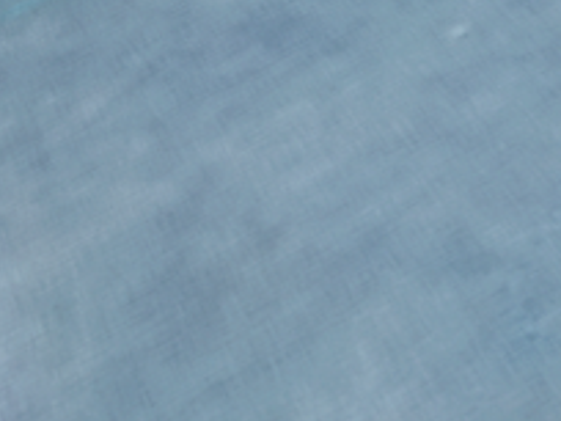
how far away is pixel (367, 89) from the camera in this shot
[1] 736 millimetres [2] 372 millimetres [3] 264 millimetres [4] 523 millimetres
[4] 523 millimetres
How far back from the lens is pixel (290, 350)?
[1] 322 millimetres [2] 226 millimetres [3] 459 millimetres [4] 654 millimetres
[3] 459 millimetres
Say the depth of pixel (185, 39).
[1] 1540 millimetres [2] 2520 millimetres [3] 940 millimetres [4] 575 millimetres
[4] 575 millimetres
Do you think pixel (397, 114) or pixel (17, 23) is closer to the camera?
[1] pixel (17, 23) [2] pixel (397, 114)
[2] pixel (397, 114)
